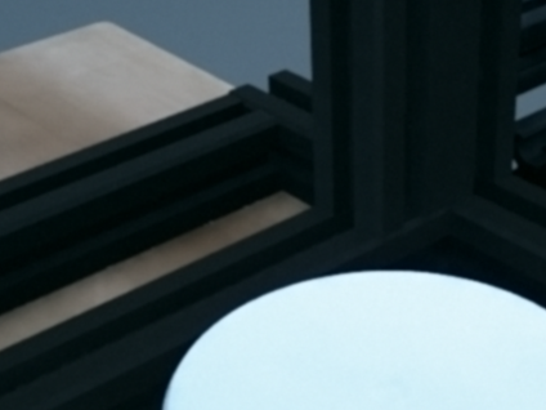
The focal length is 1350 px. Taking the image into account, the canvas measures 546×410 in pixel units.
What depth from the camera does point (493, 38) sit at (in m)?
0.27

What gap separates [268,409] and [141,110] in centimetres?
24.9

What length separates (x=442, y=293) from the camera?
136 mm

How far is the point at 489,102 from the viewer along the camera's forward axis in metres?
0.27

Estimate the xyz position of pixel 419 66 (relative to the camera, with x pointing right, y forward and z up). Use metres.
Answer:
(0.028, 0.256, 0.026)

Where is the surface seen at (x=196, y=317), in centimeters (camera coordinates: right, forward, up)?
(-1.4, 24.3, -2.0)

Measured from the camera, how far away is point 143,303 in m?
0.25

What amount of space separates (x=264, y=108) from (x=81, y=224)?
56 millimetres

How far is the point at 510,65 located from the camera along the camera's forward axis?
0.27m

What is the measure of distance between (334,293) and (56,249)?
16.1cm

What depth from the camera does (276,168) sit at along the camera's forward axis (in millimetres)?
318

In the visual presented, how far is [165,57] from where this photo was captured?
15.48 inches

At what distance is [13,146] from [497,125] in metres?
0.13

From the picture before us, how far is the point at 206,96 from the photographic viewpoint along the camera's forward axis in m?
0.37

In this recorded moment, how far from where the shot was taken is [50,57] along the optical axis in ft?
1.30

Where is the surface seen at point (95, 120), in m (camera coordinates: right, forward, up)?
(-0.047, 0.359, 0.022)
